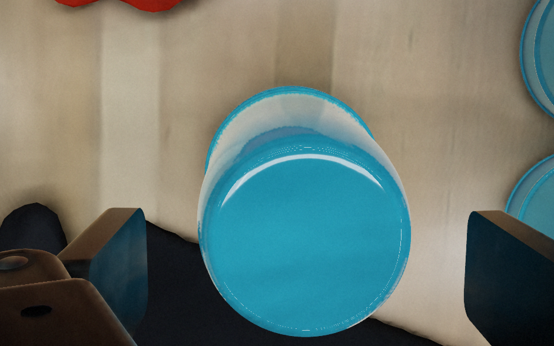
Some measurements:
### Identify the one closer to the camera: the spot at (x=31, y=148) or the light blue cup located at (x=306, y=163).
The light blue cup located at (x=306, y=163).

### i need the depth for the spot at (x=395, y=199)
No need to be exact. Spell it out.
Fifteen centimetres.

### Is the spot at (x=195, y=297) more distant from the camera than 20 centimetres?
Yes.

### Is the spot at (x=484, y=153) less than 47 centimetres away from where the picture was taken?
Yes.

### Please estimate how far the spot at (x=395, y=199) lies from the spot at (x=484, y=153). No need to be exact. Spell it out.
Fifteen centimetres.

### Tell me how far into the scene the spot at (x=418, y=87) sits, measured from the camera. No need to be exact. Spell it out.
Twenty-eight centimetres.

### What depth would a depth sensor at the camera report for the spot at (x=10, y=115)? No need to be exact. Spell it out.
Twenty-eight centimetres.

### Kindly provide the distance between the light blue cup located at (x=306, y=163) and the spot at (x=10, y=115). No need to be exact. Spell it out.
Nineteen centimetres.

